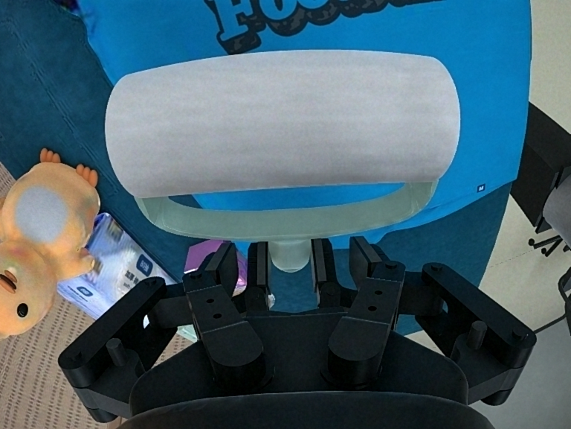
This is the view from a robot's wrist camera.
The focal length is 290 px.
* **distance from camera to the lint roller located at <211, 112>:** 66 millimeters
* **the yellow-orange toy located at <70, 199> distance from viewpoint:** 264 millimeters
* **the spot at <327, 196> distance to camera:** 344 millimeters
